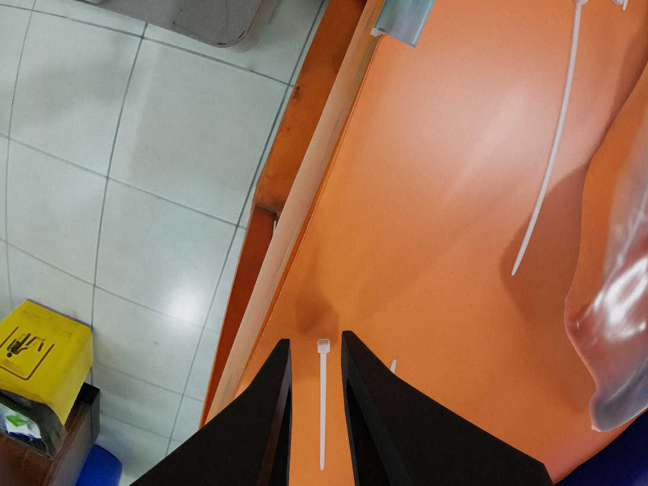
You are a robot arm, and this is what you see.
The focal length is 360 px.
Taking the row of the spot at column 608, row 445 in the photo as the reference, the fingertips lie above it.
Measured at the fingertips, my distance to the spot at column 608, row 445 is 327mm.
